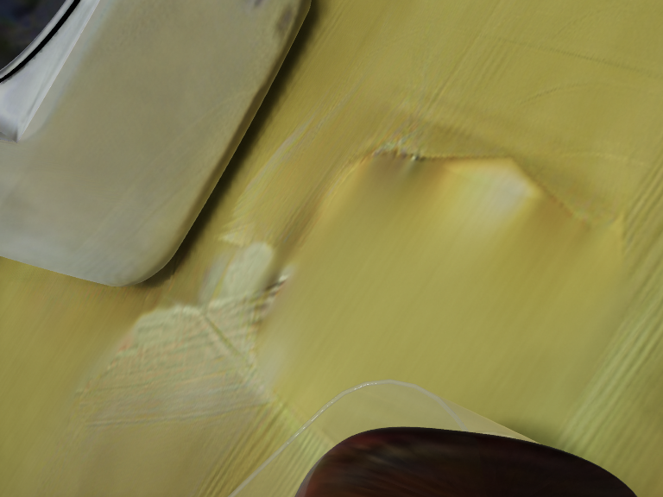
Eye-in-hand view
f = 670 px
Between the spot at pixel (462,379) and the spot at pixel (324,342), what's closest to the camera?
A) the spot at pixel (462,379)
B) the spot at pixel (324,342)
A)
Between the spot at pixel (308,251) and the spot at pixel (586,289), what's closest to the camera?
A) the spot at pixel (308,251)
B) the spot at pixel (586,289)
B)
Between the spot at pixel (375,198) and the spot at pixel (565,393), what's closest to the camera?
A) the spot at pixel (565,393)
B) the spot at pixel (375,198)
A)
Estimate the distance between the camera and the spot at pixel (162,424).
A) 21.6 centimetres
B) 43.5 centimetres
B)
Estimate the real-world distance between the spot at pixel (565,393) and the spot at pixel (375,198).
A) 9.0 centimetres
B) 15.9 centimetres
B)
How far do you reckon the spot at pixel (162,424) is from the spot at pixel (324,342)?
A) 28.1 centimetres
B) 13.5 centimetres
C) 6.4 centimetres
B)
